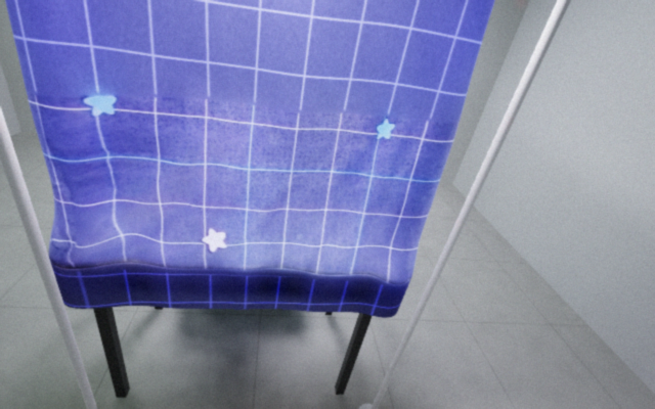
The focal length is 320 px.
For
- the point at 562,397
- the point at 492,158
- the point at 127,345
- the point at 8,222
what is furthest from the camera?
the point at 8,222

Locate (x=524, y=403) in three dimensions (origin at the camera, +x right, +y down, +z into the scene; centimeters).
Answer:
(93.8, 94.8, 152.6)

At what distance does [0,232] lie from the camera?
1.853 metres

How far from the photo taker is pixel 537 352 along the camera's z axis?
5.945ft

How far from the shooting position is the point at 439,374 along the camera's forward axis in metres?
1.576

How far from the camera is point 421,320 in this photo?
6.095 feet

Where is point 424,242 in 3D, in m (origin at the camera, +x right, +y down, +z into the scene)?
(0.777, 0.308, 2.576)

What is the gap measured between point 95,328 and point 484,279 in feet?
7.678

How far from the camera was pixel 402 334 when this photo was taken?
1745 millimetres

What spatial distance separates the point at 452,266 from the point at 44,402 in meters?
2.317

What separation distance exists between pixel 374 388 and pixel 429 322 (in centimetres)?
57.0

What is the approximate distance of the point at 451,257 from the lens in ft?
8.111

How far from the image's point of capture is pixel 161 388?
1295 millimetres

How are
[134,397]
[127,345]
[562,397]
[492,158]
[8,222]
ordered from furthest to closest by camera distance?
[8,222], [562,397], [127,345], [134,397], [492,158]

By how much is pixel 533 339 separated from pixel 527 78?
1.804m

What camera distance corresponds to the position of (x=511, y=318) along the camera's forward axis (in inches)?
79.06

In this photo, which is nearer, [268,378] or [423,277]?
[268,378]

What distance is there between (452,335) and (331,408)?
835mm

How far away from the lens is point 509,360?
1.727m

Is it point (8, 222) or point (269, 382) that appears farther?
point (8, 222)

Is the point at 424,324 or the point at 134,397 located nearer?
the point at 134,397

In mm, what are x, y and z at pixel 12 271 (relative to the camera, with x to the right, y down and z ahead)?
(-1611, 343, 1642)

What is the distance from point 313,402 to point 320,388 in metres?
0.070
